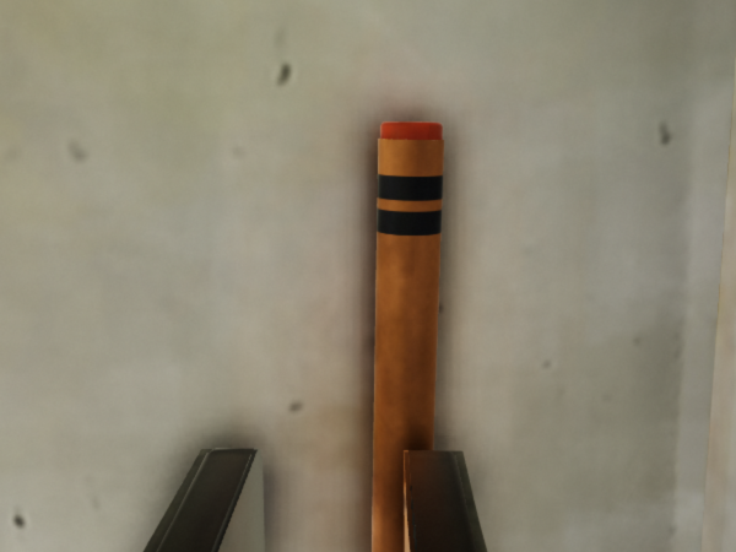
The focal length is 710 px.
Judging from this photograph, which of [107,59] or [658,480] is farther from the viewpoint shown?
[658,480]

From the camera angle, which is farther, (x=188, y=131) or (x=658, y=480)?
(x=658, y=480)

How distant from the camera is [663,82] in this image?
3.65 inches

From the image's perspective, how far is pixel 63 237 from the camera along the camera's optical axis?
85 millimetres

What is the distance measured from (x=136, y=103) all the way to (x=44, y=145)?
0.45 inches

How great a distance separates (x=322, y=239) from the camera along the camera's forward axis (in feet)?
0.294

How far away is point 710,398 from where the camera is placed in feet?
0.341

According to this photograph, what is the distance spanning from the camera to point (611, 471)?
104mm

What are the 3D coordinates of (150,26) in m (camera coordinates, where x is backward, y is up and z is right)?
(-0.081, 0.028, -0.025)

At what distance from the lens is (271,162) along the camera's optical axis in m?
0.087

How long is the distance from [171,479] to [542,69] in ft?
0.232

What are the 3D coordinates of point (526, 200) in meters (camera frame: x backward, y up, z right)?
(-0.093, 0.010, 0.021)

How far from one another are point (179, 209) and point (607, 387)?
6.3 centimetres

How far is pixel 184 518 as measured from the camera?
71mm

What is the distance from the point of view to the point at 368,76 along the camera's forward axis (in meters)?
0.087

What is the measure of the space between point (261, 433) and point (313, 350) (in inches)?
0.51

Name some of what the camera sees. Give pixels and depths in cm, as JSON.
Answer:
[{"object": "orange crayon", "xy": [404, 285], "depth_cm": 8.4}]
